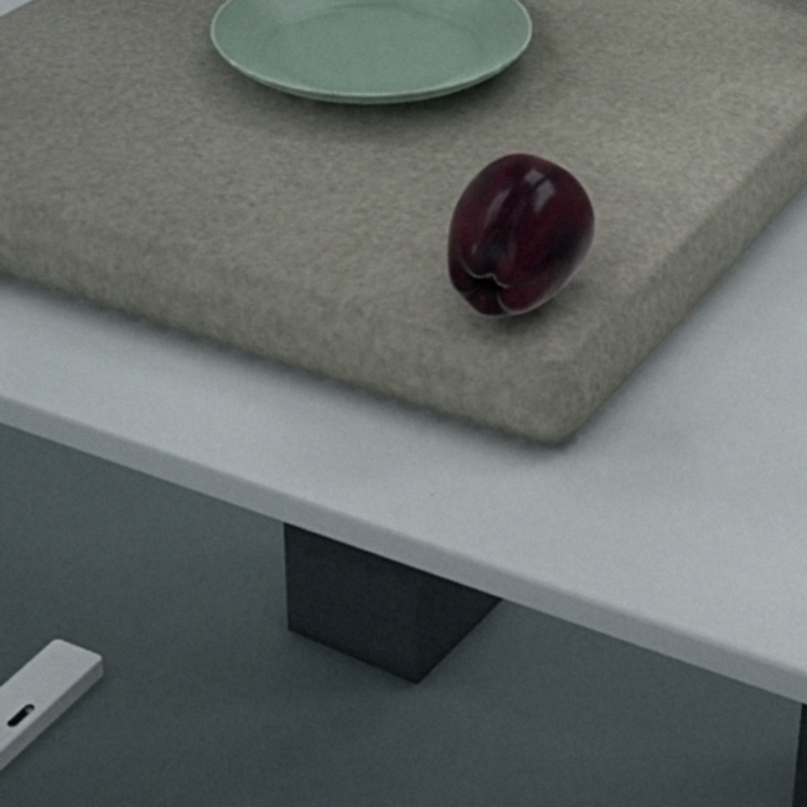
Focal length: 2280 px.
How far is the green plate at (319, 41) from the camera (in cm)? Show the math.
Physical size ≈ 18.1 cm
Opposite edges: (210, 33), (531, 33)
Size in pixels = 531 - 210 = 321 px
Distance = focal length * physical size / size in pixels = 2280 * 18.1 / 321 = 128.6 cm
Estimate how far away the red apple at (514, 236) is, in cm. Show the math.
Physical size ≈ 8.0 cm
Opposite edges: (457, 293), (575, 176)
Size in pixels = sqrt((575 - 457)^2 + (293 - 176)^2) = 166 px
Distance = focal length * physical size / size in pixels = 2280 * 8.0 / 166 = 109.9 cm
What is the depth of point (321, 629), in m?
2.03
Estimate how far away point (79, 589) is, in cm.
208.8
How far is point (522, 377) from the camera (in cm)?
104.8
